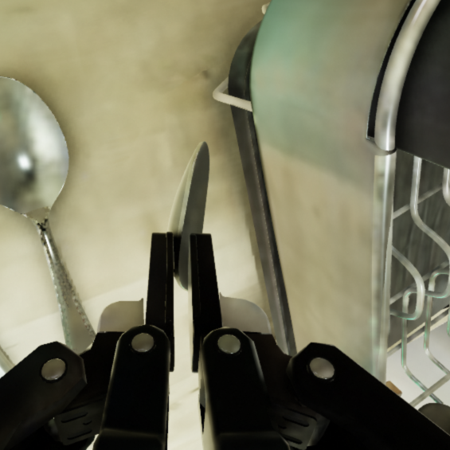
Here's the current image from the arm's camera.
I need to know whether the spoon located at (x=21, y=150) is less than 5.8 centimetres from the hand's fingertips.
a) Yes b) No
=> b
